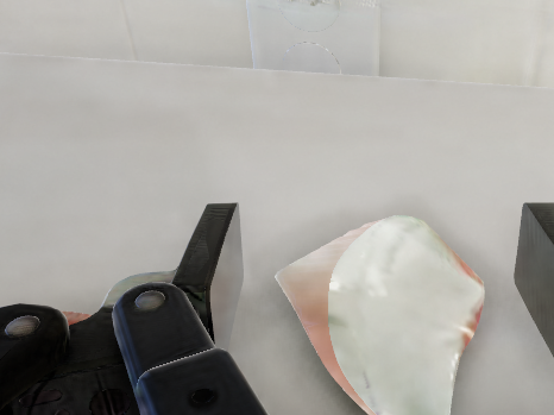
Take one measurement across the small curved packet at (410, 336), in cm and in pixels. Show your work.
True span ≈ 4.6 cm
Edge pixels: (351, 230), (450, 407)
Apparent span = sqrt((450 - 351)^2 + (407 - 230)^2) = 203 px
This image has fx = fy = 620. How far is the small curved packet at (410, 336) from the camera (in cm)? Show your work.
Distance = focal length * true span / apparent span = 620 * 4.6 / 203 = 14.0 cm
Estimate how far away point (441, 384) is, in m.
0.14
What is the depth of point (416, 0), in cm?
29.8
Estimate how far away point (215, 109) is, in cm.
23.0
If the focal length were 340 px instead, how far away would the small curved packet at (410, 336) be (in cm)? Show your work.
Distance = focal length * true span / apparent span = 340 * 4.6 / 203 = 7.7 cm
